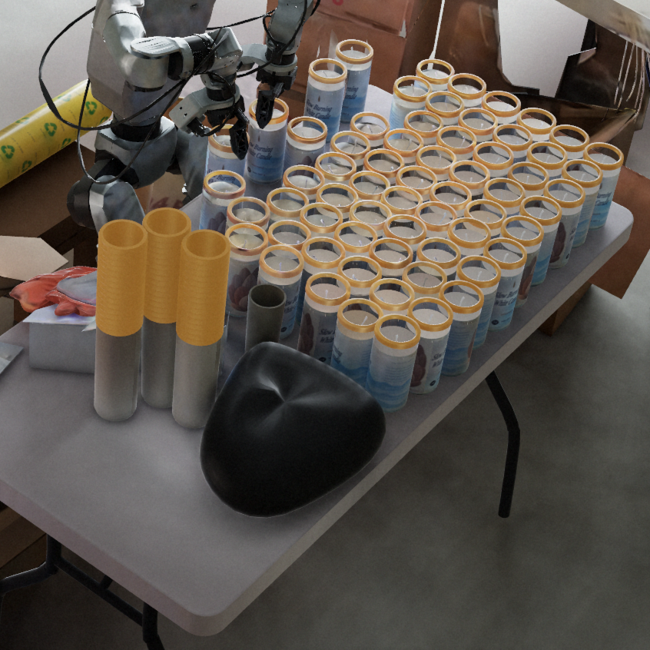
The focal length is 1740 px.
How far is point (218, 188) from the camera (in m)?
2.854
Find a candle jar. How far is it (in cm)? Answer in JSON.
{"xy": [292, 236], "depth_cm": 278.1}
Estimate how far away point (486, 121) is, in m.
3.060
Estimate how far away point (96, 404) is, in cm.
258.9
